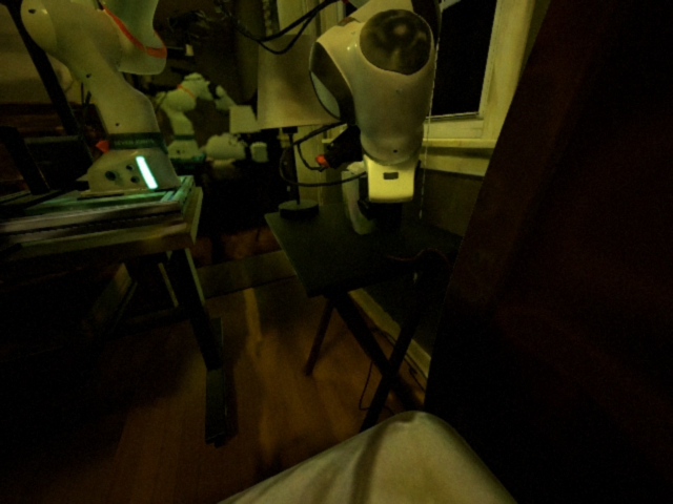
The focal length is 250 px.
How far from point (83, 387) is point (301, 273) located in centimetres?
122.8

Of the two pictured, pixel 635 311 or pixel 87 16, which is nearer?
pixel 635 311

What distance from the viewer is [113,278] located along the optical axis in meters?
0.88

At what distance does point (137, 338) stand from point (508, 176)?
5.312ft

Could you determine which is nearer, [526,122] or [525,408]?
[526,122]

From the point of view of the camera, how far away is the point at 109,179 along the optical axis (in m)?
0.63

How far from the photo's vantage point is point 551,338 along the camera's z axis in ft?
0.76

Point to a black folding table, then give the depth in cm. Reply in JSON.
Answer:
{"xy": [334, 255], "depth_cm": 49.6}

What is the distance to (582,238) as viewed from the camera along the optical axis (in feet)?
0.69

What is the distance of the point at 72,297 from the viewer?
76.9 cm

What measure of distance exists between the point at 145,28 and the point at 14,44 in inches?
33.98

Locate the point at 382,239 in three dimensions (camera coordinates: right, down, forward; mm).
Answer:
(100, -26, 555)

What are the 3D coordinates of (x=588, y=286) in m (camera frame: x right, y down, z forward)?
(0.205, 0.028, 0.207)

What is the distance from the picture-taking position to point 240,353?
1145mm

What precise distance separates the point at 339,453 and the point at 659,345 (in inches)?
10.01

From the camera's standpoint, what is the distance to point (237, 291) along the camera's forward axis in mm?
1606

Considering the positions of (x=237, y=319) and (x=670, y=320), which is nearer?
(x=670, y=320)

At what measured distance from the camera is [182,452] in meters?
0.79
